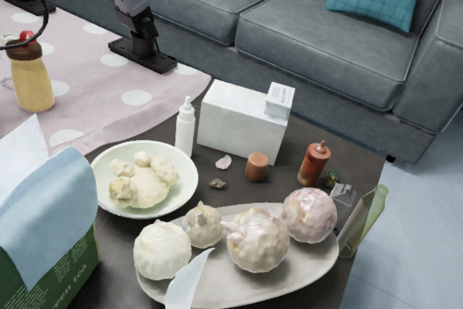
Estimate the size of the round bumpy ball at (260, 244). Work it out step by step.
Physical span ≈ 9.2 cm
Edge pixels: (244, 210), (272, 269)
Apparent span = √((272 - 244)² + (269 - 210)²) = 65 px
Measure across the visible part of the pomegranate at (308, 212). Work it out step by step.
Physical span ≈ 8.8 cm
Edge pixels: (296, 190), (323, 239)
Apparent span = √((323 - 296)² + (239 - 190)²) = 56 px
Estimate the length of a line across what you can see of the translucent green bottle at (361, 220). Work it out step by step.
Physical span ≈ 3.9 cm
Edge pixels: (351, 214), (371, 227)
Apparent span = √((371 - 351)² + (227 - 214)²) = 24 px
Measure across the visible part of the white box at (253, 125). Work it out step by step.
Physical span ≈ 18.3 cm
Edge pixels: (200, 109), (283, 134)
Apparent span = √((283 - 200)² + (134 - 109)²) = 87 px
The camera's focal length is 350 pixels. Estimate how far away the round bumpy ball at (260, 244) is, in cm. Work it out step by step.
Depth = focal length × physical span / apparent span = 350 × 9.2 / 65 = 49.5 cm
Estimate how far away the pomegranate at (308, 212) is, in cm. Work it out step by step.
Depth = focal length × physical span / apparent span = 350 × 8.8 / 56 = 55.0 cm
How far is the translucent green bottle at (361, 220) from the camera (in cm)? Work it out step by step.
Depth = focal length × physical span / apparent span = 350 × 3.9 / 24 = 56.9 cm
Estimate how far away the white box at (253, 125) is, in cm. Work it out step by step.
Depth = focal length × physical span / apparent span = 350 × 18.3 / 87 = 73.6 cm
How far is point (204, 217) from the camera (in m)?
0.502
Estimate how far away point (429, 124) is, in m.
1.387
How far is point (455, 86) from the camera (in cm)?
127.1
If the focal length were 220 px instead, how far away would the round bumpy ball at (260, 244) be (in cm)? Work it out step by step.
Depth = focal length × physical span / apparent span = 220 × 9.2 / 65 = 31.1 cm
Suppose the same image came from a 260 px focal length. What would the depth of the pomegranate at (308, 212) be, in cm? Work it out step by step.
Depth = focal length × physical span / apparent span = 260 × 8.8 / 56 = 40.9 cm
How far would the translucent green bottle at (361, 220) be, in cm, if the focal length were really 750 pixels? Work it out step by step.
Depth = focal length × physical span / apparent span = 750 × 3.9 / 24 = 121.9 cm
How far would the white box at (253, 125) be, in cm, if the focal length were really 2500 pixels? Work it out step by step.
Depth = focal length × physical span / apparent span = 2500 × 18.3 / 87 = 525.9 cm
